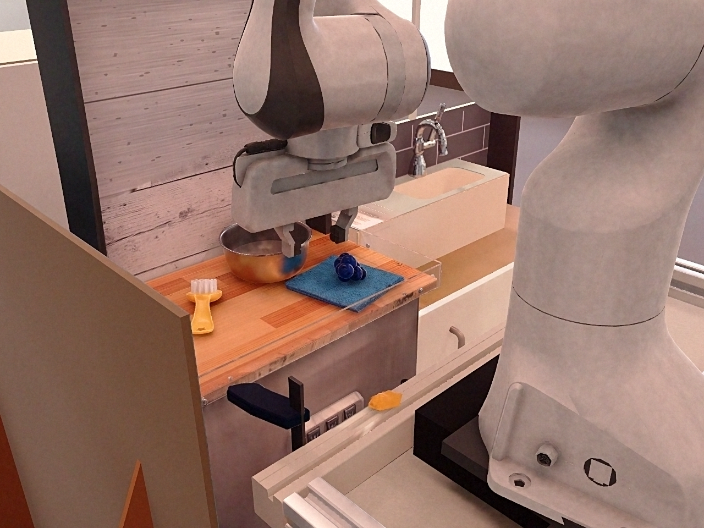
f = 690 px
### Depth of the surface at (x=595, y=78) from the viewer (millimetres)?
about 376 mm

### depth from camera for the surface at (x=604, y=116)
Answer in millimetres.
about 483 mm

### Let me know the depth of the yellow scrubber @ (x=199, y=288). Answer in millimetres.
about 788 mm

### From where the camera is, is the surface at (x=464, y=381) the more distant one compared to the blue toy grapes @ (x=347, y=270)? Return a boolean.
false

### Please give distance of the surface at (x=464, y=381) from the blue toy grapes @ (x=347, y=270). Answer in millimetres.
about 214 mm

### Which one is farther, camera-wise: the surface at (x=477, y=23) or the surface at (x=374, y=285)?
the surface at (x=374, y=285)

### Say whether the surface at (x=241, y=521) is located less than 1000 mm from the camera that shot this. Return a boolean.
true

